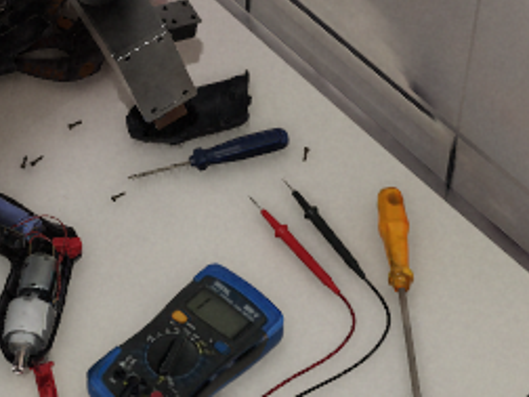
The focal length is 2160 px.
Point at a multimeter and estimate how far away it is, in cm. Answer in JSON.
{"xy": [196, 322], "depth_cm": 160.7}
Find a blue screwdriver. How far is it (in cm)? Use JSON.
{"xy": [261, 148], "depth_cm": 173.9}
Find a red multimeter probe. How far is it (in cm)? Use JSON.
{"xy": [320, 272], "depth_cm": 166.8}
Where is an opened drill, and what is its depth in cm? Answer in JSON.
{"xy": [28, 339], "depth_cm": 159.3}
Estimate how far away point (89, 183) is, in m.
1.729
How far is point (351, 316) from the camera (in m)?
1.650
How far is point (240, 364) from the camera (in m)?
1.593
